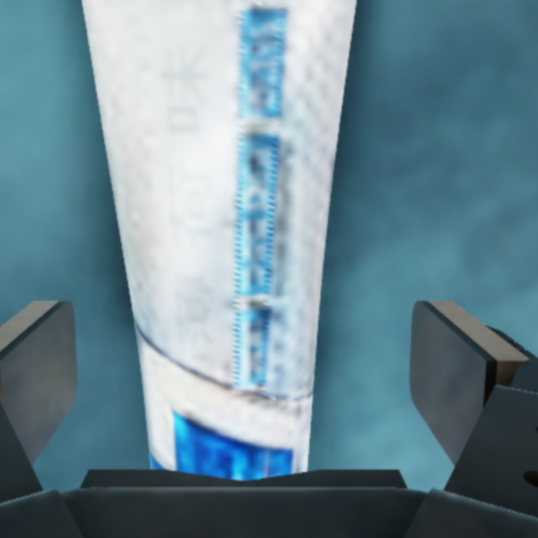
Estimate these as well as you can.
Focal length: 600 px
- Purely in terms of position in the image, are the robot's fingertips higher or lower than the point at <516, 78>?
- In the image, the robot's fingertips appear lower than the point at <516, 78>.
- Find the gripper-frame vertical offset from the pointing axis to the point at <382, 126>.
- Move 46 mm up.
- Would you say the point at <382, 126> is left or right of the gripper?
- That's right.
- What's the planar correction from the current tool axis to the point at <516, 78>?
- Adjust 59 mm to the right and 55 mm up.
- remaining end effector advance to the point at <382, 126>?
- 16 mm from the fingertips.
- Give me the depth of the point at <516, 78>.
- Around 130 mm.
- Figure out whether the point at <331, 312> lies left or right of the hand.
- The point at <331, 312>? right.
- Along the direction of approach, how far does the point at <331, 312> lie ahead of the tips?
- I'd say 27 mm.
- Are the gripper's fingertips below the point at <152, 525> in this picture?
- No.
